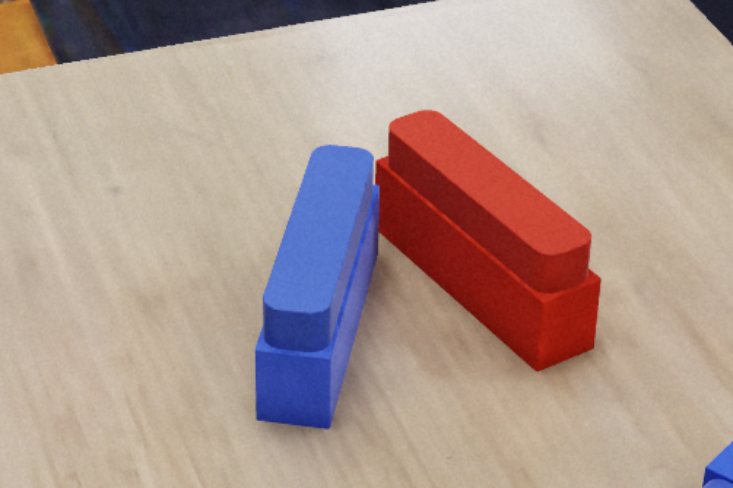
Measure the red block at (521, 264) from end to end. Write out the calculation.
Physical size ~ 12.8 cm
Opposite edges: (388, 146), (595, 330)
Size in the image = sqrt((595 - 388)**2 + (330 - 146)**2) = 277 px
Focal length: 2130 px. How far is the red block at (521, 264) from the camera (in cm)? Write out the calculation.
Depth = focal length * physical size / size in the image = 2130 * 12.8 / 277 = 98.4 cm
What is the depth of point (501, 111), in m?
1.077
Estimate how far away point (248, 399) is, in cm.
90.0
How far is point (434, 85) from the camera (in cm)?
109.8
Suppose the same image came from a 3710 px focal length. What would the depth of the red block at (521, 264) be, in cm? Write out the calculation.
Depth = focal length * physical size / size in the image = 3710 * 12.8 / 277 = 171.4 cm
